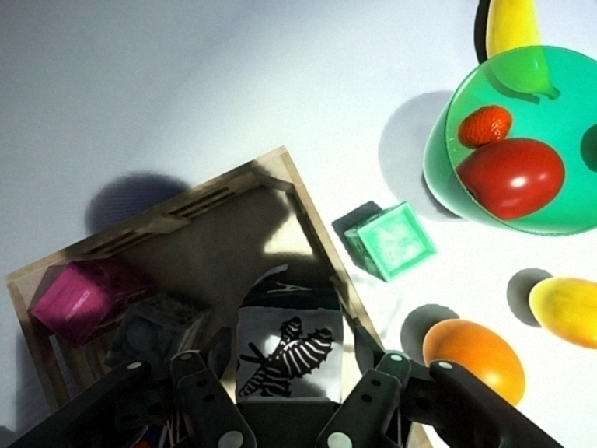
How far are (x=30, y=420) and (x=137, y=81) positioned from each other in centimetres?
40.4

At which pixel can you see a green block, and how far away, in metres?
(377, 236), 0.187 metres

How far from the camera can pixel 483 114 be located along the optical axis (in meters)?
0.20

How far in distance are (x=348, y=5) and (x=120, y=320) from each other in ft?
1.49

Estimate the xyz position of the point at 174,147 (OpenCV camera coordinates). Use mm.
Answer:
(-149, -92, 248)

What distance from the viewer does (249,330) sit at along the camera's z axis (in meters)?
0.15

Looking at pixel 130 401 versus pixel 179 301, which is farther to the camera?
pixel 179 301

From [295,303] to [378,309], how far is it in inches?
4.90

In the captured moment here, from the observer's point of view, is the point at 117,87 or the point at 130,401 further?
the point at 117,87

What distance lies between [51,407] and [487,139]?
0.46 m

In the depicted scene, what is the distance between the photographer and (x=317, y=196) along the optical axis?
242mm

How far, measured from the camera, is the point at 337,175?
0.24 m

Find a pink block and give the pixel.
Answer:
[95, 300]

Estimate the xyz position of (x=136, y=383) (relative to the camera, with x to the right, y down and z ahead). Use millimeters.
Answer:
(-63, 63, 81)

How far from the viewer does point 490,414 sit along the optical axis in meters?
0.06

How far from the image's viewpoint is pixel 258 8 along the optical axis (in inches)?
10.26

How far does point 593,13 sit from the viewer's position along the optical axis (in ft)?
0.83

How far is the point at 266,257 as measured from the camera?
234 mm
